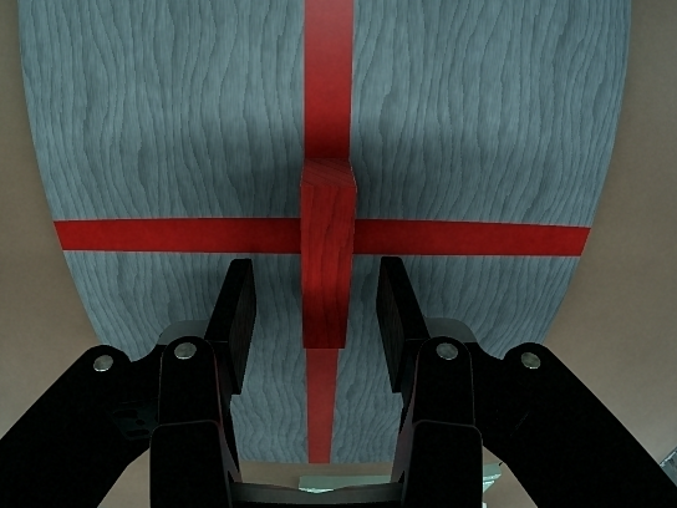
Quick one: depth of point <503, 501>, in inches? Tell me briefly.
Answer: The distance between the lens and point <503, 501> is 13.8 in.
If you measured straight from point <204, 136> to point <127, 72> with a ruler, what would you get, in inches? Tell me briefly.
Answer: A straight line from point <204, 136> to point <127, 72> would be 1.4 in long.
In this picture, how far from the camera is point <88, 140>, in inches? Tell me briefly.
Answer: In camera coordinates, point <88, 140> has a depth of 3.9 in.
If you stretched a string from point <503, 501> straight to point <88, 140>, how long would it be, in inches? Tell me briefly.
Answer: The distance of point <503, 501> from point <88, 140> is about 20.7 in.
